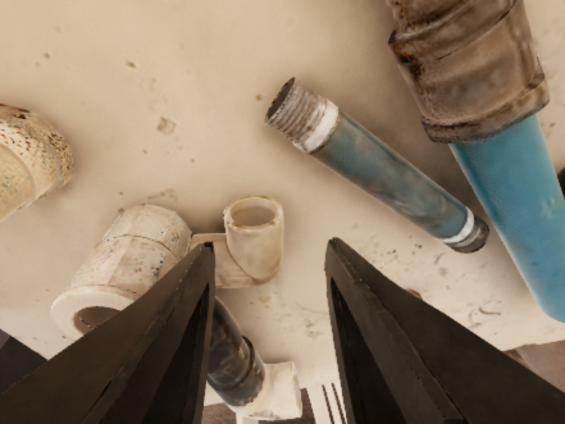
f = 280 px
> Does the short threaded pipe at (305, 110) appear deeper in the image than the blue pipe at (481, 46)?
Yes.
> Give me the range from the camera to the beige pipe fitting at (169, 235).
5.1in.
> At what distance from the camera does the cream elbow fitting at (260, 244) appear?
4.7in.
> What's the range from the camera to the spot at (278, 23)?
3.7in.
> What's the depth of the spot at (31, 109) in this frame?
4.1in.
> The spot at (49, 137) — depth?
4.2in.
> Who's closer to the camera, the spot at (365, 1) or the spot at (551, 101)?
The spot at (365, 1).
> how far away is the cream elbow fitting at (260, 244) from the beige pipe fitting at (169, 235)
1.7in.
